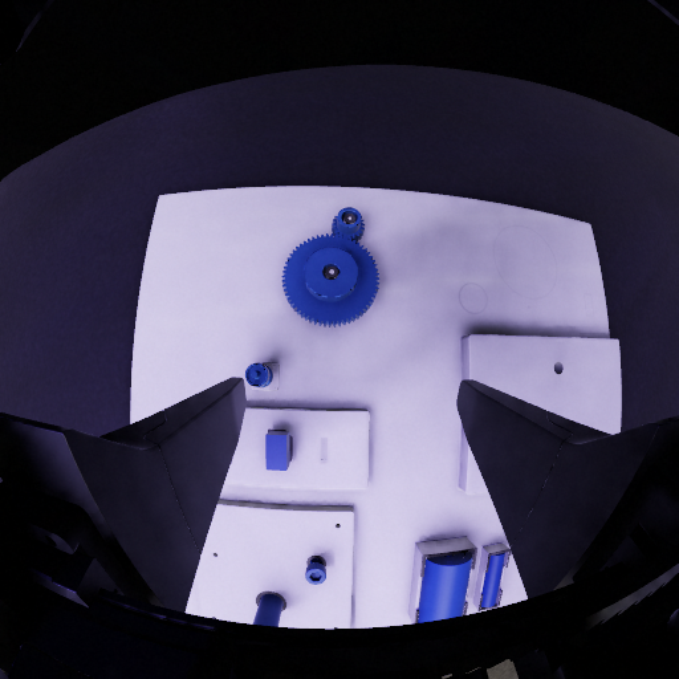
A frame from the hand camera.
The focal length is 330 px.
[request] fingertips to the thin blue rod at (x=493, y=588), forward component along the approach axis only (m)? Answer in JSON.
[reply] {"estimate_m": 0.007}
[request] Tell me the sideways offset of the thin blue rod at (x=493, y=588) relative to the end effector. Report lengths in m. Answer in JSON. Positive means left.
[reply] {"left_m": -0.108}
[request] Say the move that gets the fingers lined up with the point at (x=440, y=524). Report lengths in m. Answer in JSON. Positive means left and up.
[reply] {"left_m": -0.067, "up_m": -0.134}
[request] How far must you still advance to be level with the small blue gear (m)? Answer in JSON.
[reply] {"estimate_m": 0.122}
[request] How far forward is the point at (x=395, y=112), measured from the fingertips along where the gripper points (m)? Answer in JSON.
[reply] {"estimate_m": 0.211}
